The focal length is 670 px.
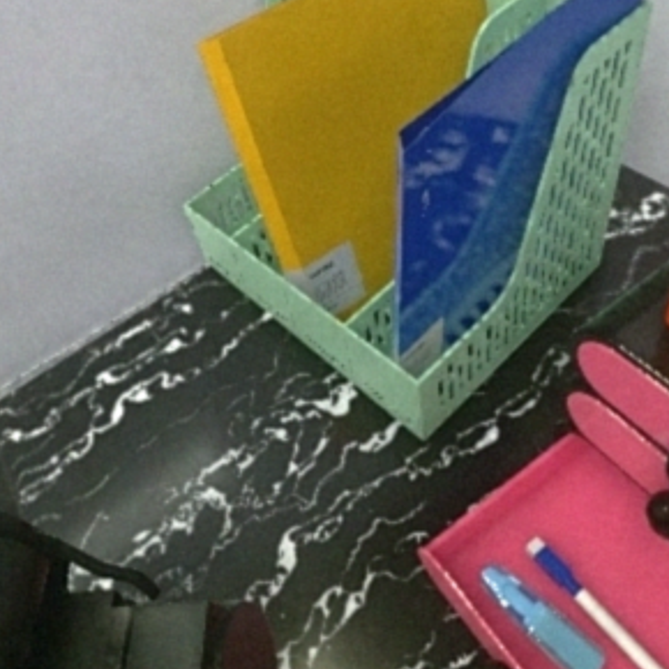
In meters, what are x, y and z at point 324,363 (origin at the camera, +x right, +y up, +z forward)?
(-0.012, -0.025, 0.655)

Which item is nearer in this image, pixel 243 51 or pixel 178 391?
pixel 243 51

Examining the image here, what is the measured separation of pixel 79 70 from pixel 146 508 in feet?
1.286

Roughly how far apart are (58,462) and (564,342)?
1.572ft

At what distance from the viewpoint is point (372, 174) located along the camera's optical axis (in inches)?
22.91

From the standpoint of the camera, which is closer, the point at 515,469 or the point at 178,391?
the point at 515,469

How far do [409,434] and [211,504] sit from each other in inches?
7.07

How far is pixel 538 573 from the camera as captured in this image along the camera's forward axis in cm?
52.1

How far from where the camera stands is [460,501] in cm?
56.5

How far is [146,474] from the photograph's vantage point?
2.015 feet

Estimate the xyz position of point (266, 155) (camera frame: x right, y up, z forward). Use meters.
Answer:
(-0.054, 0.142, 0.513)

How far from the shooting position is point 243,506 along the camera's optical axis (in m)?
0.586

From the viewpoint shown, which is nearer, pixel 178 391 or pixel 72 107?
pixel 72 107

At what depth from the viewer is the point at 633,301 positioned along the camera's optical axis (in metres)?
0.433

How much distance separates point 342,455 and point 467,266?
197 millimetres

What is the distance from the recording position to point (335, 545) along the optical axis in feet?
1.831

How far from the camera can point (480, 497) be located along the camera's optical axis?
56.5 centimetres
